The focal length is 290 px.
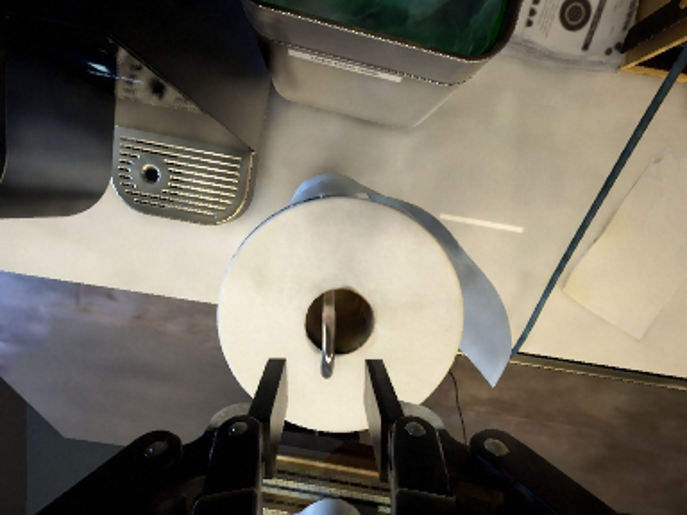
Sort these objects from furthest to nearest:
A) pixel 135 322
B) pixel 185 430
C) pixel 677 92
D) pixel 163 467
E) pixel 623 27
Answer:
pixel 185 430
pixel 135 322
pixel 677 92
pixel 623 27
pixel 163 467

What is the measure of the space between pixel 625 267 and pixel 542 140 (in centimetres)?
26.1

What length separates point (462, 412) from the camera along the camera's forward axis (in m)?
1.55

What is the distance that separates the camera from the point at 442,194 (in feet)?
1.60

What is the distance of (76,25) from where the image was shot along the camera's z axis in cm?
13.3

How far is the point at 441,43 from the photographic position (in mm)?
396

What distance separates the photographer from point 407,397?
7.12 inches

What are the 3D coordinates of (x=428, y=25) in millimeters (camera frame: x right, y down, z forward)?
(103, -287, 372)

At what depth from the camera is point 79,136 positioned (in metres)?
0.22

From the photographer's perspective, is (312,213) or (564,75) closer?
(312,213)

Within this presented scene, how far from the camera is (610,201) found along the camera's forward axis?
1.666 feet

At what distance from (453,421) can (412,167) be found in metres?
1.53

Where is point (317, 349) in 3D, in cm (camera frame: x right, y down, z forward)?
(-1.6, 5.4, 17.2)

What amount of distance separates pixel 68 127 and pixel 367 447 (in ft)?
2.73

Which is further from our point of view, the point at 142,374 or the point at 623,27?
the point at 142,374

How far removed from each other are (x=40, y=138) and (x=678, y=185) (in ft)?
2.66

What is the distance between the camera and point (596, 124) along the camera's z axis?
1.593ft
